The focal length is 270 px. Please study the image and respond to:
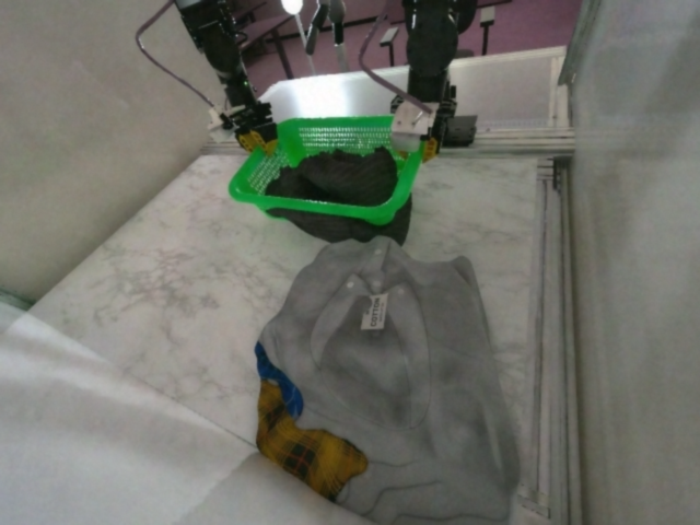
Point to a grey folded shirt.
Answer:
(369,354)

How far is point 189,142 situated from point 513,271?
1203 millimetres

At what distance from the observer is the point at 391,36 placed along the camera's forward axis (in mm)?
1748

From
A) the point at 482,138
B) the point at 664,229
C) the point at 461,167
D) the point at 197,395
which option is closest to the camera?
the point at 664,229

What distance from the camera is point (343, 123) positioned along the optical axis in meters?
0.595

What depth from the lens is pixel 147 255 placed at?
2.422 ft

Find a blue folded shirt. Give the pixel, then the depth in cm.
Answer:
(265, 368), 37.3 cm

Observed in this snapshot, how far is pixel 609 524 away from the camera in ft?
0.860

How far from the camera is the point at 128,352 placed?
0.547m

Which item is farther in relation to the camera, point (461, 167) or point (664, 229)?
point (461, 167)

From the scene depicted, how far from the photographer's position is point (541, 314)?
0.429 meters

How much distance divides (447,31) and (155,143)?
105.9 centimetres

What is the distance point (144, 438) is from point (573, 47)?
110.8 cm

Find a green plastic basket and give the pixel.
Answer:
(241,184)

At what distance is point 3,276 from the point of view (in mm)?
706

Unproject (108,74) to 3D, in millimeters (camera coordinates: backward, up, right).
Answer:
(-825, 568, -731)

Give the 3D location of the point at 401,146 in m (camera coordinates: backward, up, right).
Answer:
(-0.399, 0.171, 0.076)

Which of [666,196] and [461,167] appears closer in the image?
[666,196]

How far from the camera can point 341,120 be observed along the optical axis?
59.5 centimetres

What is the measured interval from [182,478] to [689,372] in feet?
1.208
